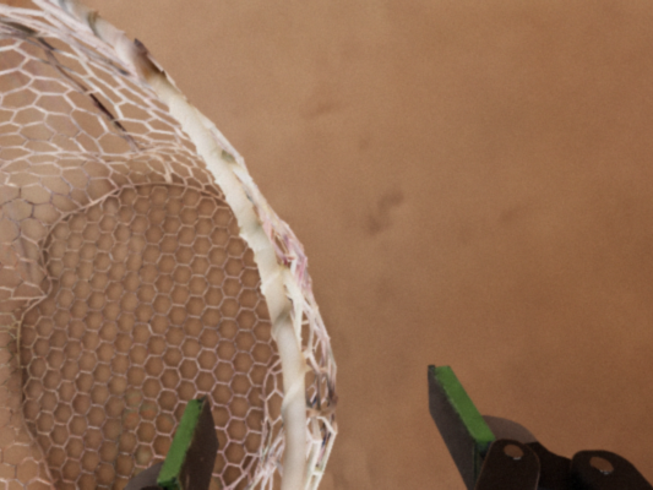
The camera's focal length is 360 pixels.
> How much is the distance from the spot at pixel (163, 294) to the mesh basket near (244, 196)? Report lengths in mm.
456 mm
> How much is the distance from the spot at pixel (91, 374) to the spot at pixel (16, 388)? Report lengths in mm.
119 mm
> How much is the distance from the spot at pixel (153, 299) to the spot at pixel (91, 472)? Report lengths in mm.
259 mm
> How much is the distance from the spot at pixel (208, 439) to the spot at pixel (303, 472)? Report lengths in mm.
37 mm
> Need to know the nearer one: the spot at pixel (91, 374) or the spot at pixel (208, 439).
the spot at pixel (208, 439)
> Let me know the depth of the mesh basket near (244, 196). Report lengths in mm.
147 mm
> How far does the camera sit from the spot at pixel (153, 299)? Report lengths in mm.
536 mm
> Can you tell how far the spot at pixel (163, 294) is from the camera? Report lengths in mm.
537 mm
